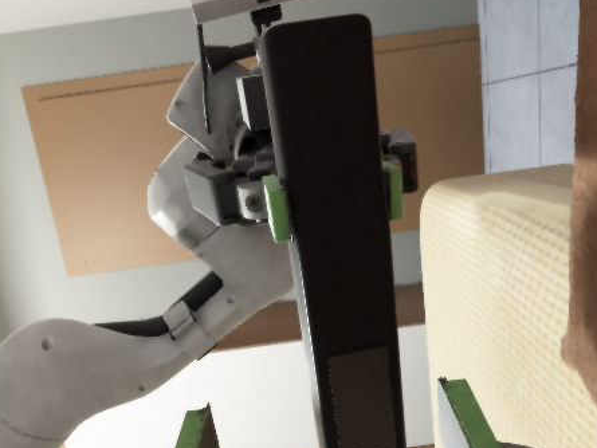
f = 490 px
Input: Please report the distance between the lens and the black tv remote @ x=340, y=234. Round it.
Output: 21 centimeters
Input: Please report the distance between the lens and the spot at pixel x=328, y=230. Round it.
Output: 21 centimeters
Input: Please report the distance between the lens and the spot at pixel x=116, y=329. Round it.
Output: 52 centimeters
Input: Please report the distance between the lens and the spot at pixel x=408, y=181. Round it.
Output: 26 centimeters
Input: Please report the distance between the lens and the spot at pixel x=484, y=389. Round it.
Output: 89 centimeters
Input: Please report the distance between the lens and the spot at pixel x=495, y=250. Round it.
Output: 79 centimeters
Input: Roughly how far is the black tv remote @ x=340, y=234 from the spot at pixel x=495, y=250 in the actual scene? Round it.
Output: 65 centimeters
Input: Could you estimate how far the spot at pixel x=558, y=275 is from the camera? Round it.
Output: 60 centimeters
